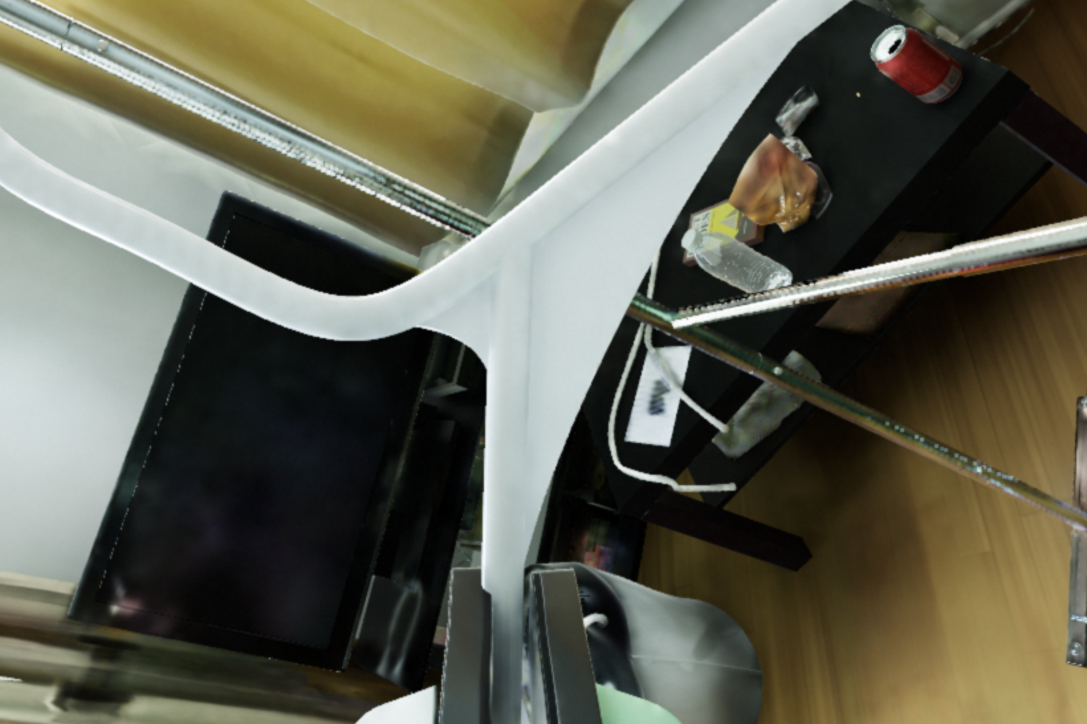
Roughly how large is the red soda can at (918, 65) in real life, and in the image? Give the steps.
Real size ≈ 13.1 cm
Edge pixels: (879, 36), (954, 92)
Apparent size = √((954 − 879)² + (92 − 36)²) = 94 px
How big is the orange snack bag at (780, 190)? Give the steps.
Real size ≈ 12.7 cm
Edge pixels: (745, 165), (810, 211)
Apparent size = √((810 − 745)² + (211 − 165)²) = 80 px
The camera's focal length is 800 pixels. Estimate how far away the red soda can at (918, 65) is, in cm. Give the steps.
Depth = focal length × real size / apparent size = 800 × 13.1 / 94 = 111.5 cm
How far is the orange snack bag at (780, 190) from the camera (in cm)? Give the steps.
Depth = focal length × real size / apparent size = 800 × 12.7 / 80 = 127.0 cm
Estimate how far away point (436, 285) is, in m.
0.122
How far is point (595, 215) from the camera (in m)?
0.122
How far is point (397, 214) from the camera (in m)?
2.032
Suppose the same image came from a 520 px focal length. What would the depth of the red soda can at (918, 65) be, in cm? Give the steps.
Depth = focal length × real size / apparent size = 520 × 13.1 / 94 = 72.5 cm
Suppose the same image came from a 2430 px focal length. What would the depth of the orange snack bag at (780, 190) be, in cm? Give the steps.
Depth = focal length × real size / apparent size = 2430 × 12.7 / 80 = 385.8 cm
